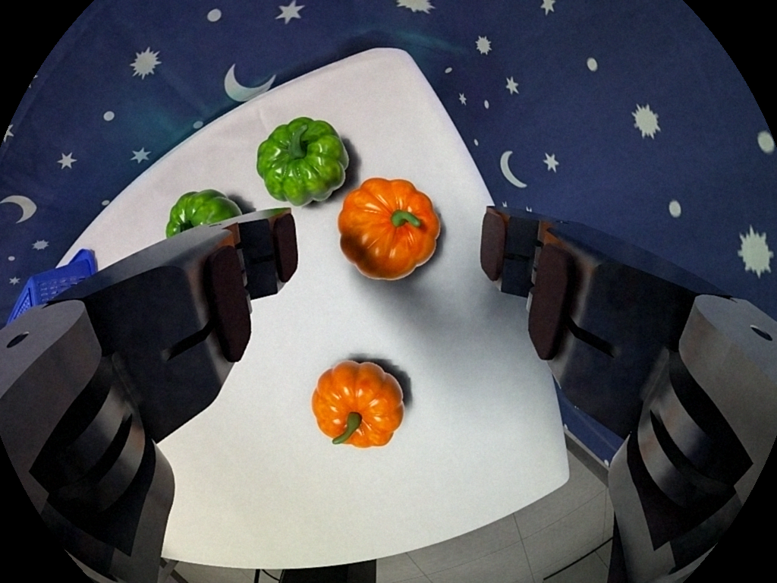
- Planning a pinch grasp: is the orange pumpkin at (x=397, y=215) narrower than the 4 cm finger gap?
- no
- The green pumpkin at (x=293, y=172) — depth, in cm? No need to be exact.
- 20 cm
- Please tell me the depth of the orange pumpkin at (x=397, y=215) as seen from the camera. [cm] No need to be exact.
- 20 cm
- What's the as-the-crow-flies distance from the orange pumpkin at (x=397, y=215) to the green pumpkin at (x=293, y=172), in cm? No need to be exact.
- 9 cm
